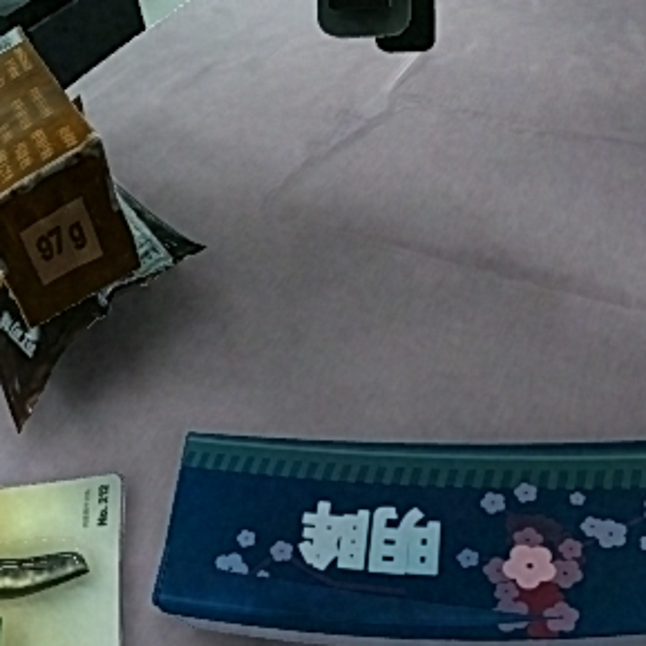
The direct distance between the dark blue glasses case at pixel (244, 535) and the brown cookie box at pixel (50, 202) works out to twelve centimetres.
The estimated depth of the dark blue glasses case at pixel (244, 535) from the camera is eighteen centimetres.
The range from the camera to the spot at pixel (30, 374) is twenty-four centimetres.
Looking through the camera, the brown cookie box at pixel (50, 202) is about twenty centimetres away.
In camera coordinates, the spot at pixel (278, 513) has a depth of eighteen centimetres.
Looking at the spot at pixel (12, 260) and the spot at pixel (412, 609), the camera sits closer to the spot at pixel (412, 609).
Seen from the camera, of the spot at pixel (137, 285) and the spot at pixel (177, 492) the further one is the spot at pixel (137, 285).
Between the spot at pixel (177, 492) and the spot at pixel (137, 285), the distance is nine centimetres.
